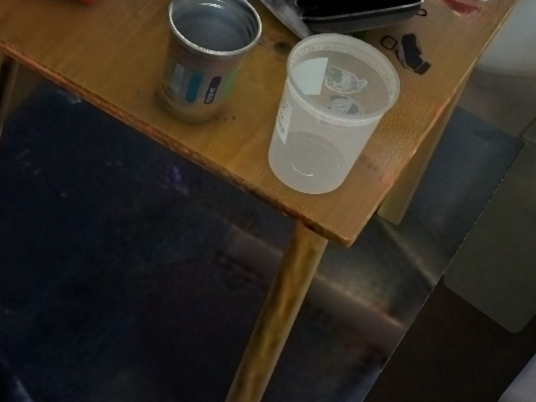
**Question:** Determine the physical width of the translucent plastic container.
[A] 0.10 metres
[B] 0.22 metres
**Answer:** A

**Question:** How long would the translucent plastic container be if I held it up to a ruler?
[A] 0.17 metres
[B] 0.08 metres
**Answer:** A

